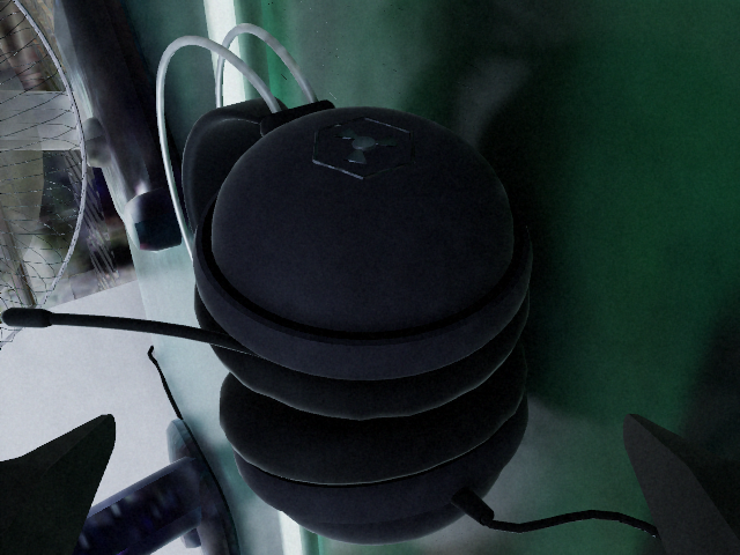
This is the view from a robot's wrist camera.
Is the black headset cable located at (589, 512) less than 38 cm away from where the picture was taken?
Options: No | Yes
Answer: Yes
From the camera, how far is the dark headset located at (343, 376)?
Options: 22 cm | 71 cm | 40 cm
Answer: 22 cm
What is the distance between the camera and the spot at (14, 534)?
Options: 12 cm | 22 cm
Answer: 12 cm
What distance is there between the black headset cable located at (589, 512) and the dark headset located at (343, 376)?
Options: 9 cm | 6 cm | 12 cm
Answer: 9 cm
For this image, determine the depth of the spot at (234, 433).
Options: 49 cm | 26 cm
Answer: 26 cm
